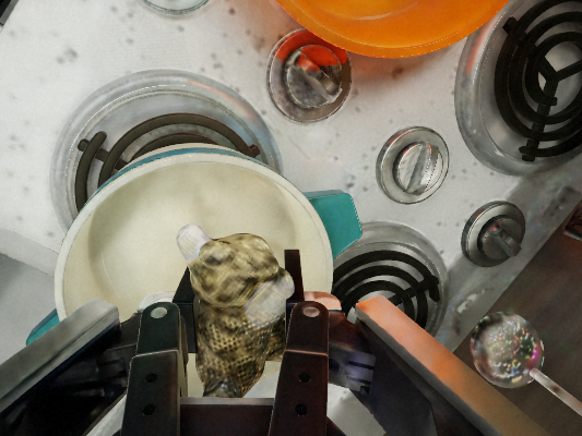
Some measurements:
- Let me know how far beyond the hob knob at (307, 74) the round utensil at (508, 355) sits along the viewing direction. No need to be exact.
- 4 cm.
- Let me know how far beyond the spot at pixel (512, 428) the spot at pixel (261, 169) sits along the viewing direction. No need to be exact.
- 9 cm.
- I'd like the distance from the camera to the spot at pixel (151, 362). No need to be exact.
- 10 cm.
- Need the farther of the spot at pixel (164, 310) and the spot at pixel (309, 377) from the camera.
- The spot at pixel (164, 310).
